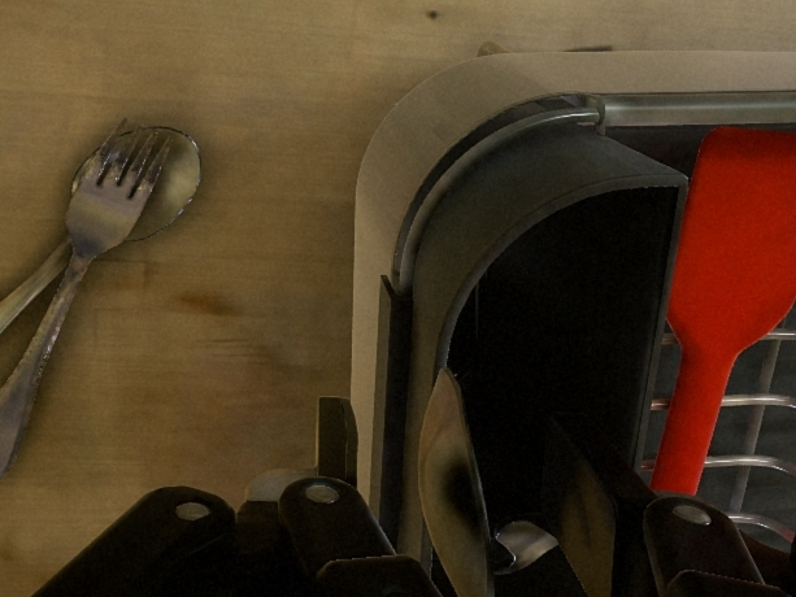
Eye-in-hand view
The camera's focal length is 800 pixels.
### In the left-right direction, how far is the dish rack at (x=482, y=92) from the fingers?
right 0.020 m

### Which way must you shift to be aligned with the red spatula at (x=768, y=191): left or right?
right

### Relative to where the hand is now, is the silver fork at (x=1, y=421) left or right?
left

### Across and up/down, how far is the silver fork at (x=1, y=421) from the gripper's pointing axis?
left 0.164 m and down 0.077 m

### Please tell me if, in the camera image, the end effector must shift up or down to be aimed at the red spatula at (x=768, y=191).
up

